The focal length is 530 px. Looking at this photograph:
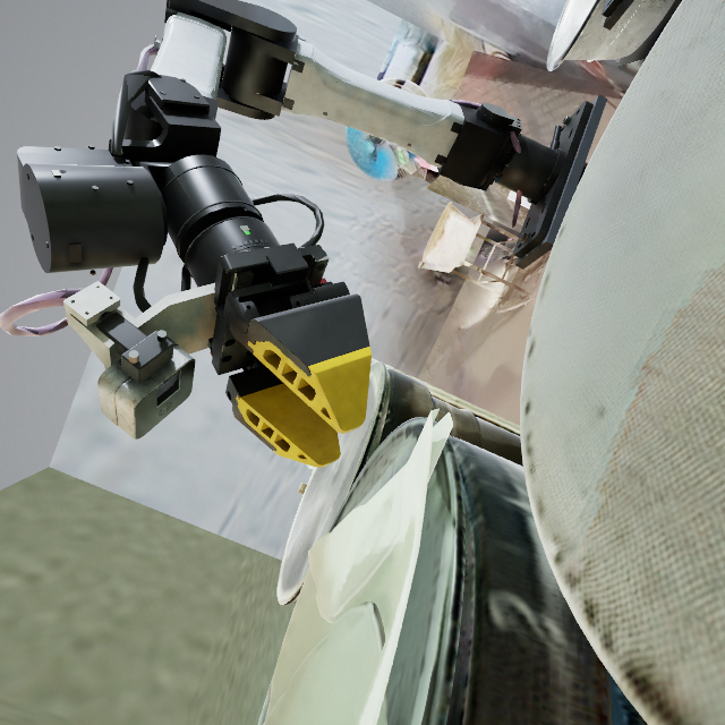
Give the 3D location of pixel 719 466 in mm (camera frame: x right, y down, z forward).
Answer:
(86, 25, 127)

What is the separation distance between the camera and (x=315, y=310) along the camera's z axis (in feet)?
0.86

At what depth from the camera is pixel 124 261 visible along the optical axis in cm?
30.0

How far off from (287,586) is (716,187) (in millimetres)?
734

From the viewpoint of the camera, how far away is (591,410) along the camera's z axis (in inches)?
7.34

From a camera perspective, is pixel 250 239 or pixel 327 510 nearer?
pixel 250 239

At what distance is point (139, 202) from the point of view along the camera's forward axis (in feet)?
0.95

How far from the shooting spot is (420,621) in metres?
0.25

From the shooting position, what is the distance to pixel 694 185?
0.20 metres

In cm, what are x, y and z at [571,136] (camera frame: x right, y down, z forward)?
(25.4, -27.5, 64.2)

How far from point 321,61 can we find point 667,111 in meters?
0.41

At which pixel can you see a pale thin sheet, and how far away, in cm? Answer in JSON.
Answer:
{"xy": [343, 667], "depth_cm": 31.7}

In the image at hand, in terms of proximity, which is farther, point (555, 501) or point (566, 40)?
point (566, 40)

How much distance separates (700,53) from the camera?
233 mm

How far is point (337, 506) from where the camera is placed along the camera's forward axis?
0.69 metres

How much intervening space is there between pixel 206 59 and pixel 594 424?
1.488 ft

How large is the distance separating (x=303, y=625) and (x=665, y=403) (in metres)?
0.43
